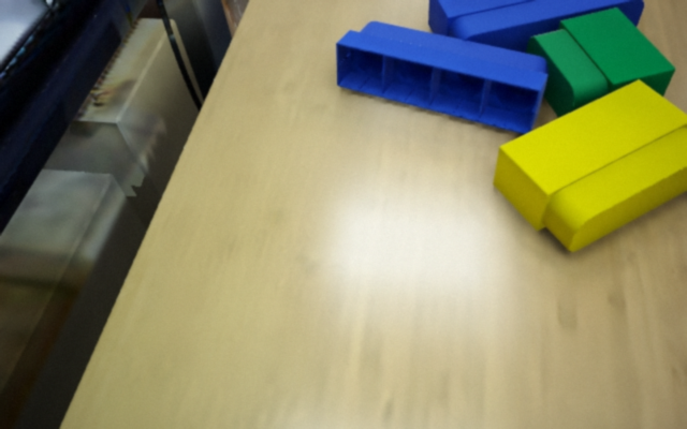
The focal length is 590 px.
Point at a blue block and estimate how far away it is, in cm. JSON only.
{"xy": [452, 67], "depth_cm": 34.2}
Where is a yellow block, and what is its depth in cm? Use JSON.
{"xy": [620, 167], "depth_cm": 29.2}
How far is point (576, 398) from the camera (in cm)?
25.6
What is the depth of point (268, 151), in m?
0.361
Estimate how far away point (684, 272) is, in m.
0.287
